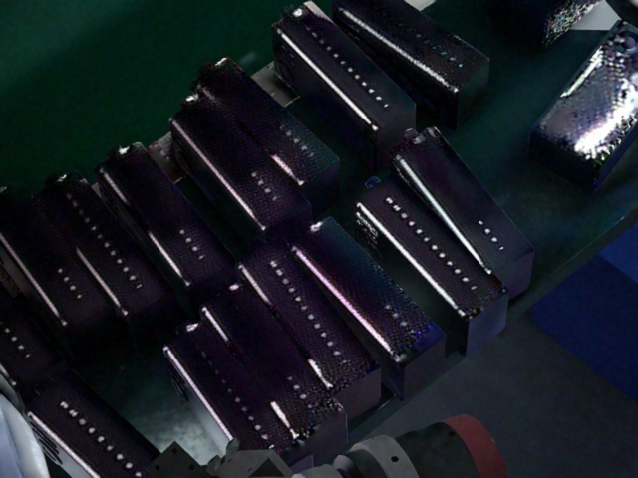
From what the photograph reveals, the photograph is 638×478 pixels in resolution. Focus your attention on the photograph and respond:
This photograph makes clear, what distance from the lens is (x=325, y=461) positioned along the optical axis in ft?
4.828

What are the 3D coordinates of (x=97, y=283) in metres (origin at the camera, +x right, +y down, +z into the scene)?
(-0.184, 0.037, 1.459)

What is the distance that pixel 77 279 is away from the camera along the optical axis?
1461 millimetres

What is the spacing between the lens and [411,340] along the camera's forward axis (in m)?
1.424

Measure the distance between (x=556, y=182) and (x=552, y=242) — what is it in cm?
6.2

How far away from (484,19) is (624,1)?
0.439 ft

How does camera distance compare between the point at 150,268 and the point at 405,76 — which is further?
the point at 405,76

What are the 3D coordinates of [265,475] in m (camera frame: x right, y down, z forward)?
(-0.033, 0.148, 1.099)

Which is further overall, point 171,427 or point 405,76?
point 405,76

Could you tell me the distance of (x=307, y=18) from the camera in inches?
62.48

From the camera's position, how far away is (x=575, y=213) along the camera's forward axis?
1560mm

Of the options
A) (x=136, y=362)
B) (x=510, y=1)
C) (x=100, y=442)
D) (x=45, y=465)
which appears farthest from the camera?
(x=510, y=1)

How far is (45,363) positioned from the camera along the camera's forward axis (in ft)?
4.669

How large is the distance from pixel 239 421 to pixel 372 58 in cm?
39.6

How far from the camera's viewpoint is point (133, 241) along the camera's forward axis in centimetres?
147.9

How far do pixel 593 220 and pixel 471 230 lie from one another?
143 mm

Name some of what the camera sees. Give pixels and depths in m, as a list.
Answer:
- black rectangular box [587, 139]: 1.541 m

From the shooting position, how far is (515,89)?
1628 mm
